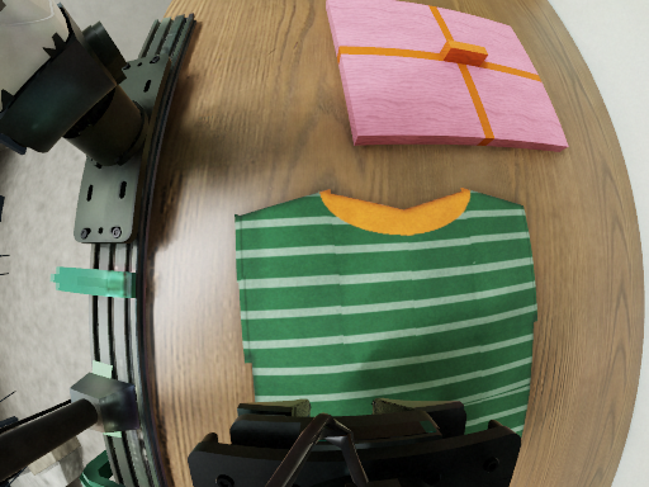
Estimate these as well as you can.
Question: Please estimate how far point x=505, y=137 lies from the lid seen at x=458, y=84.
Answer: ~82 mm

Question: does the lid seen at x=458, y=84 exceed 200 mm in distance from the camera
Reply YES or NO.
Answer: YES

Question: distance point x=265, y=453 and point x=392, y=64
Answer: Roughly 346 mm.

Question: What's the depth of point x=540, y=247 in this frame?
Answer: Roughly 285 mm from the viewpoint.

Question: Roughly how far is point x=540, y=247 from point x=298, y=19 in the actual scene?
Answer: Roughly 412 mm.

